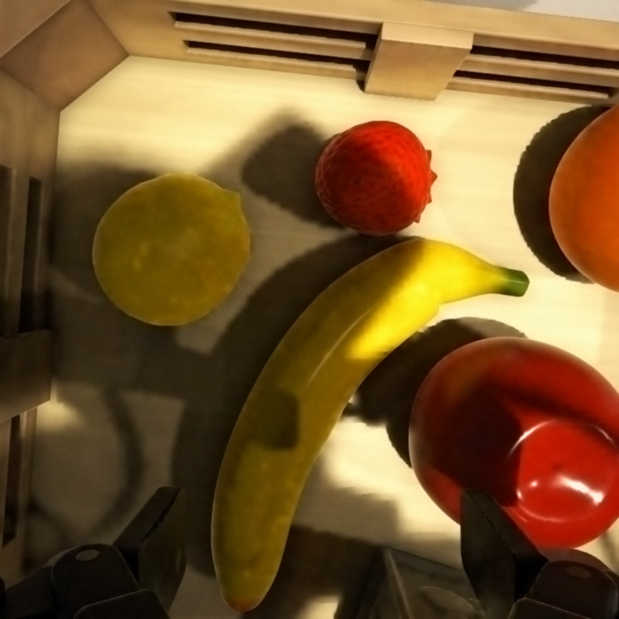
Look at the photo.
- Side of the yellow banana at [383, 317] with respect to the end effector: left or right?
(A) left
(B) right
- (B) right
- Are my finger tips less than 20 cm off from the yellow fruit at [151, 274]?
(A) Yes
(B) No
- (A) Yes
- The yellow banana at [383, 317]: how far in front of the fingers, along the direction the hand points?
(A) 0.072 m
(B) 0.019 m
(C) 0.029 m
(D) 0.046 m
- (D) 0.046 m
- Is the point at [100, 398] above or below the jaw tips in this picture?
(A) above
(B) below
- (A) above
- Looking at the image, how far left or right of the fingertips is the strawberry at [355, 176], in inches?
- 0.5 in to the right.
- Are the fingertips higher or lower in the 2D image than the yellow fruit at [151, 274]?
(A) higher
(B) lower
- (B) lower
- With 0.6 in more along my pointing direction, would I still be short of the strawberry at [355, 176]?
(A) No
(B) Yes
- (B) Yes
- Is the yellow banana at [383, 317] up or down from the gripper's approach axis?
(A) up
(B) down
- (A) up
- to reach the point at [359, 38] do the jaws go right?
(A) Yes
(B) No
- (A) Yes
